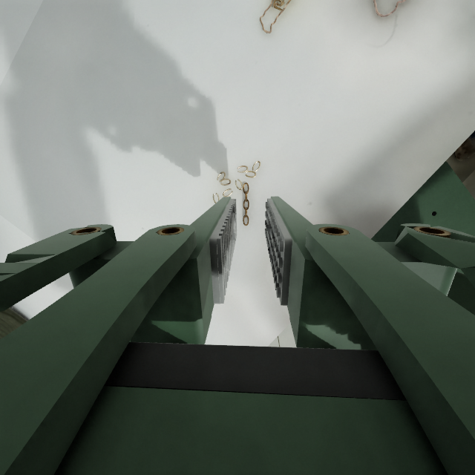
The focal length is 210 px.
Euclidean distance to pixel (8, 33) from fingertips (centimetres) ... 28.1
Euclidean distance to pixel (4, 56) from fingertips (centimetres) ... 27.8
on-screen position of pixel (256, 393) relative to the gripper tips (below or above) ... below
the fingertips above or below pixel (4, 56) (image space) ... below
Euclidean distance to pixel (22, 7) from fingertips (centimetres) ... 28.0
